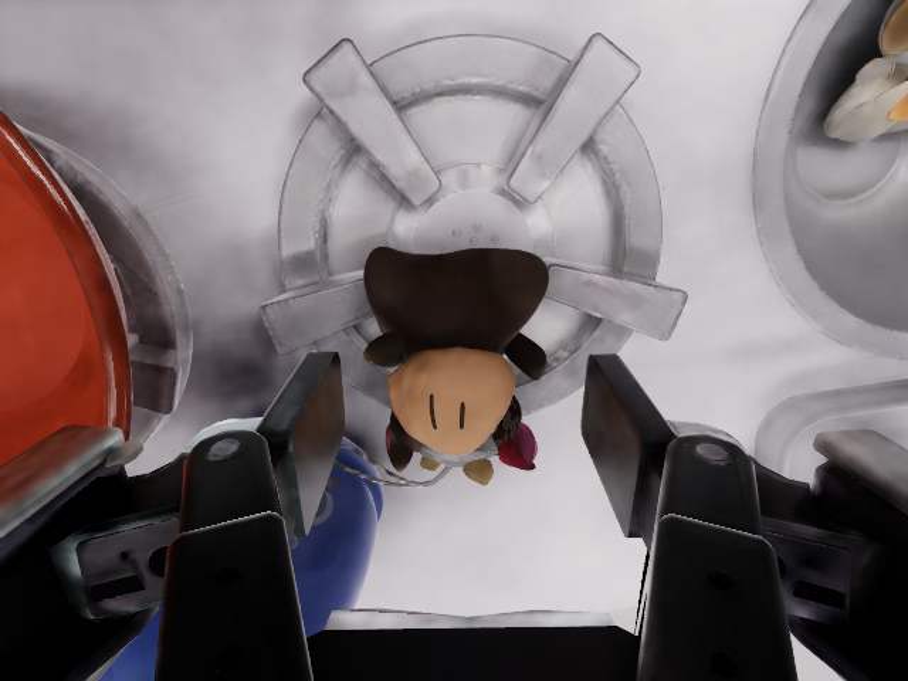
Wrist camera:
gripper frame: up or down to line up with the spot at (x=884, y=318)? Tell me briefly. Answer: You'd move down.
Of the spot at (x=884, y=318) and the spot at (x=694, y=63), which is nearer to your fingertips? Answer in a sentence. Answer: Between the spot at (x=694, y=63) and the spot at (x=884, y=318), the end-of-arm tool is nearest to the spot at (x=694, y=63).
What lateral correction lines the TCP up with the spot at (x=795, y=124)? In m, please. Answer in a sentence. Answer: Compared with the fingertips, the spot at (x=795, y=124) sits off to the side by 0.153 m to the right.
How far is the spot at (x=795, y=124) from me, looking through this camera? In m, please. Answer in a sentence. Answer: The photo places the spot at (x=795, y=124) at a depth of 0.232 m.
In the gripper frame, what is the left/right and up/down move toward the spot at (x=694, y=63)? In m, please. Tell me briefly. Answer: Shift 0.077 m to the right and 0.077 m up.
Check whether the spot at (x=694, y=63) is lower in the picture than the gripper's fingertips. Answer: No.
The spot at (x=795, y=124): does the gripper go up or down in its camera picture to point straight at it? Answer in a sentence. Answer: In the camera picture, the vertical way to aim at the spot at (x=795, y=124) is up.
